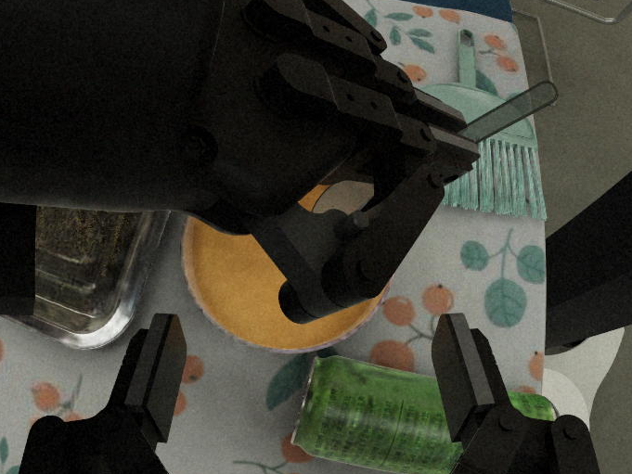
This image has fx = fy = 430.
As seen in the photo, which lies farther from the camera: the mint green brush at [502, 181] or the grey spoon at [541, 96]? -> the mint green brush
Give me the range from the camera to the spot at [169, 67]. -> about 60 millimetres
how far is the mint green brush at [502, 181] from the grey spoon at [541, 96] in real life -> about 168 millimetres
For the log: distance between the spot at [289, 306] and the spot at [169, 67]? -> about 61 millimetres
What margin of depth does the spot at [435, 31] have over the spot at [188, 94]? -> about 297 millimetres
Is the camera closer to the spot at [480, 473] than to the spot at [165, 115]? Reply YES or NO. -> NO
Which one is more in the foreground, the spot at [404, 457] or the spot at [289, 306]? -> the spot at [289, 306]
